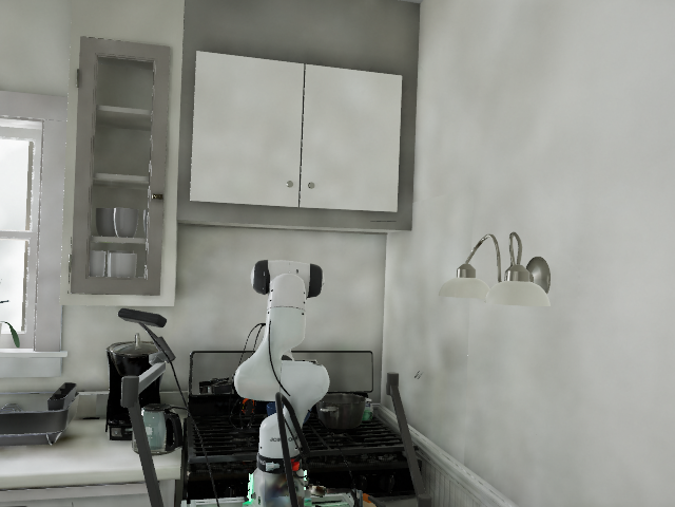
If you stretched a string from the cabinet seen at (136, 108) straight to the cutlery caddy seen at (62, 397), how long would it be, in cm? 105
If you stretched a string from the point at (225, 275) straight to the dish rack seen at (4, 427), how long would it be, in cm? 95
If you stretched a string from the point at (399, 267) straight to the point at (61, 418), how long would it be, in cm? 137
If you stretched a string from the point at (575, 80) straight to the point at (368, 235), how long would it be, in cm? 143
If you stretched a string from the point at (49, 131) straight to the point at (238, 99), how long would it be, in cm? 77
